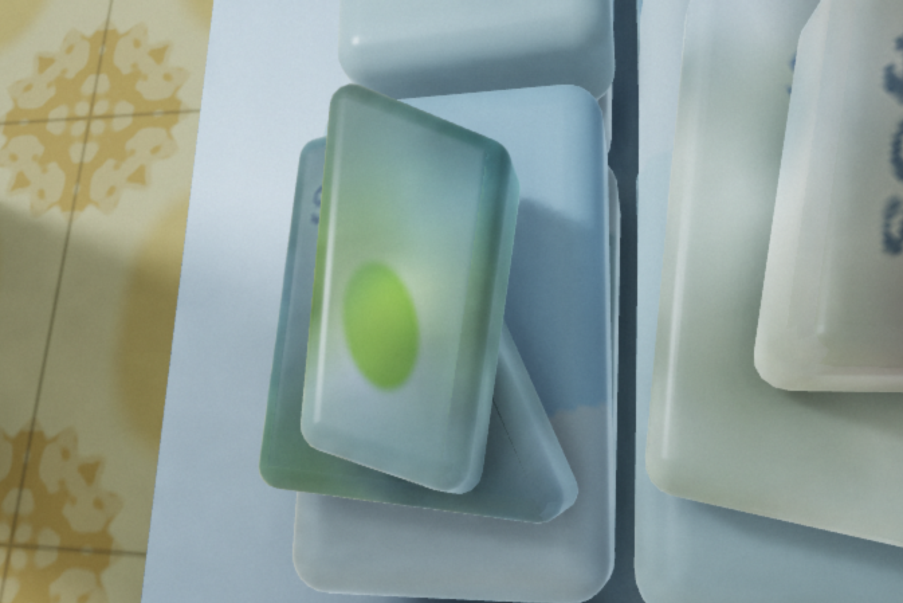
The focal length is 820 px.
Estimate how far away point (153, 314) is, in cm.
54.6
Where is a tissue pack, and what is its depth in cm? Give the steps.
Location: (459, 188)
Endpoints: (381, 471), (429, 112)
Apparent span = sqrt((429 - 381)**2 + (471 - 112)**2) = 362 px
Real span ~ 8.7 cm
Distance from the camera = focal length * real span / apparent span = 820 * 8.7 / 362 = 19.7 cm
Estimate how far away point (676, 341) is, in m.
0.15
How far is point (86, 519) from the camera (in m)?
0.52
